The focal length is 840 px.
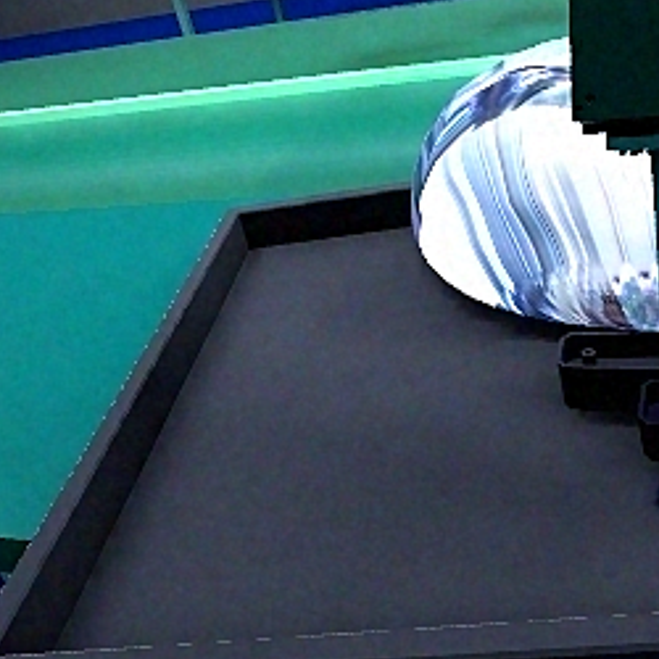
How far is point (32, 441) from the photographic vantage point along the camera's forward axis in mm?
598

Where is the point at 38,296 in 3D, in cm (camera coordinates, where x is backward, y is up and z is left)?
(-79.6, 3.3, 26.6)

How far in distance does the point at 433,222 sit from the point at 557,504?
0.23m

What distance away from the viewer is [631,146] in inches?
14.02

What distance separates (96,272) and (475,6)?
0.91 metres

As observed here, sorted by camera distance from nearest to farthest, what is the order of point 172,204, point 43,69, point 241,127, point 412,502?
point 412,502, point 172,204, point 241,127, point 43,69

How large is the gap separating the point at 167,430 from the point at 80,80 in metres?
1.22

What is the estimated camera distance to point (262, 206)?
0.73 metres

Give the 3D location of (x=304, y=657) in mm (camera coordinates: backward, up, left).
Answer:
(-343, -125, 9)

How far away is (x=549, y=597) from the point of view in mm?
379

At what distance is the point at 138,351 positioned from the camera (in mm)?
665

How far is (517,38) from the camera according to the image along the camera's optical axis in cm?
116.9

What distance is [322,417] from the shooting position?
0.53 metres

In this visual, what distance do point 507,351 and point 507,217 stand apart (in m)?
0.09

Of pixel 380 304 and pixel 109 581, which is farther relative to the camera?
pixel 380 304

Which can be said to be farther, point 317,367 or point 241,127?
point 241,127

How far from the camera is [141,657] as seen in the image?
364mm
